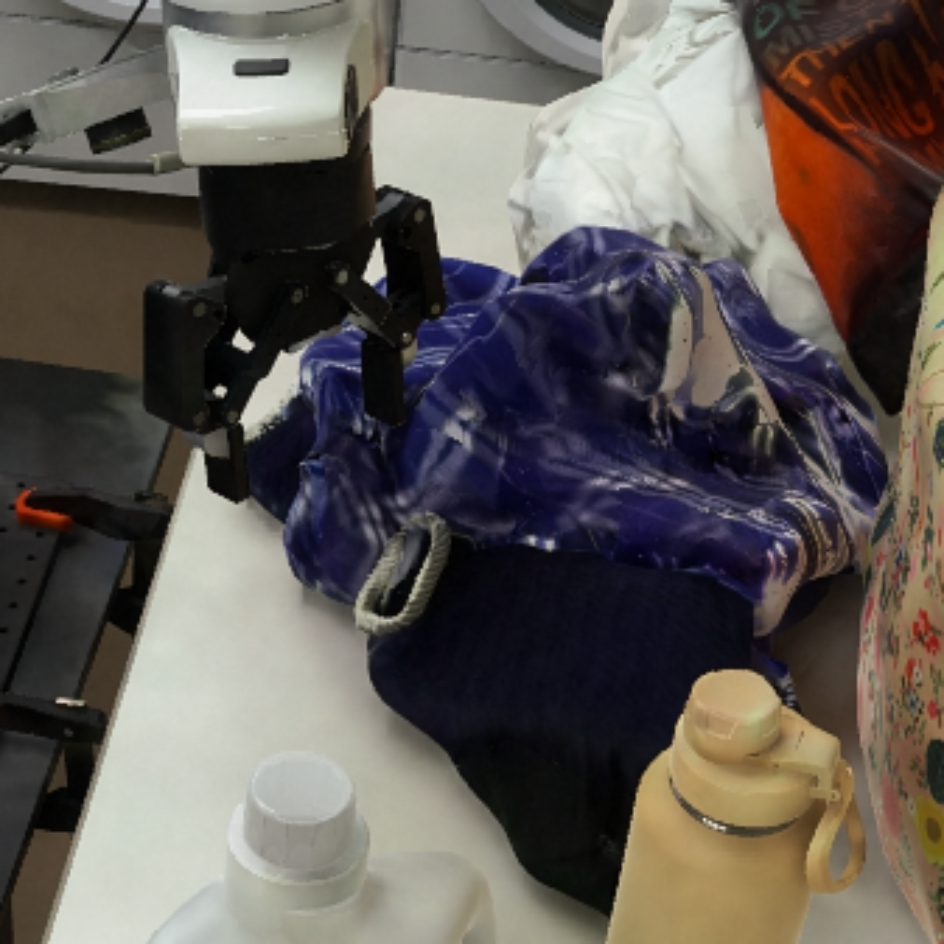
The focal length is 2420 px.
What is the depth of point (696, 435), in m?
1.463
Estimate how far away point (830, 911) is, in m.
1.351
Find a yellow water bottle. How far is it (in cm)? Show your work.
Position in the image: (757, 861)
Edges: (616, 896), (800, 938)
Apparent size = sqrt((800 - 616)**2 + (938 - 896)**2) = 189 px
True size ~ 8.9 cm
Distance = focal length * true size / apparent size = 2420 * 8.9 / 189 = 114.0 cm
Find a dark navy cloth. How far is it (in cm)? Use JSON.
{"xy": [556, 687], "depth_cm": 135.4}
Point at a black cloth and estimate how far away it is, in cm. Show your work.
Position in the image: (564, 841)
Edges: (522, 865), (568, 773)
Apparent size = sqrt((568 - 522)**2 + (865 - 773)**2) = 103 px
True size ~ 5.7 cm
Distance = focal length * true size / apparent size = 2420 * 5.7 / 103 = 133.9 cm
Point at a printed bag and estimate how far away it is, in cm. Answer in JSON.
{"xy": [861, 194], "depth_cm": 155.9}
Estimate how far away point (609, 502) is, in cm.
140.7
